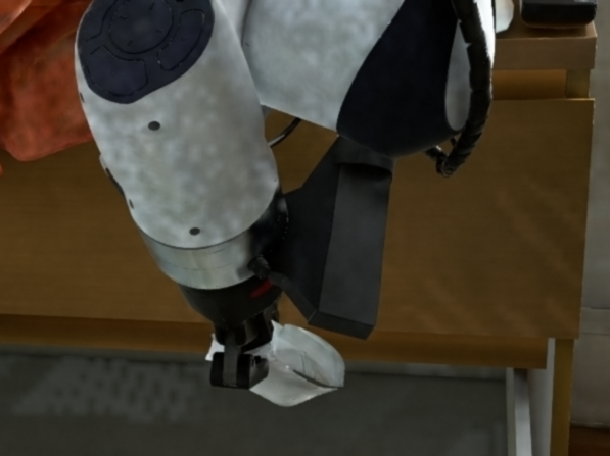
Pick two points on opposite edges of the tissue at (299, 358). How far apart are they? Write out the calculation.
Real size ≈ 6.2 cm
Edges: (277, 403), (312, 333)
Apparent size = √((312 - 277)² + (403 - 333)²) = 78 px
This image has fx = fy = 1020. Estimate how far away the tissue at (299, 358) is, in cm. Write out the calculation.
Depth = focal length · real size / apparent size = 1020 · 6.2 / 78 = 81.1 cm
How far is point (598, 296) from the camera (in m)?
1.353
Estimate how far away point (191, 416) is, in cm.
108.7
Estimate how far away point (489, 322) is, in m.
0.827
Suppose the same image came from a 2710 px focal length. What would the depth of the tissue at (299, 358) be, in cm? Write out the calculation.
Depth = focal length · real size / apparent size = 2710 · 6.2 / 78 = 215.4 cm
